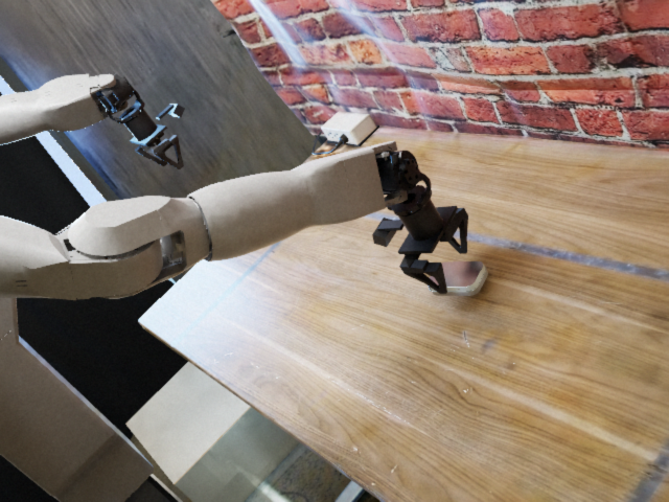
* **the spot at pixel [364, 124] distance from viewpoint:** 1.9 m.
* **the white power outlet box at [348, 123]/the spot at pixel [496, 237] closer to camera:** The spot at pixel [496, 237].
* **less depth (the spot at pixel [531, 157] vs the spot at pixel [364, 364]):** The spot at pixel [364, 364].
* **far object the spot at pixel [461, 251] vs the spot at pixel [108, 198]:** The spot at pixel [108, 198].
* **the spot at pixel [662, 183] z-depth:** 1.2 m.
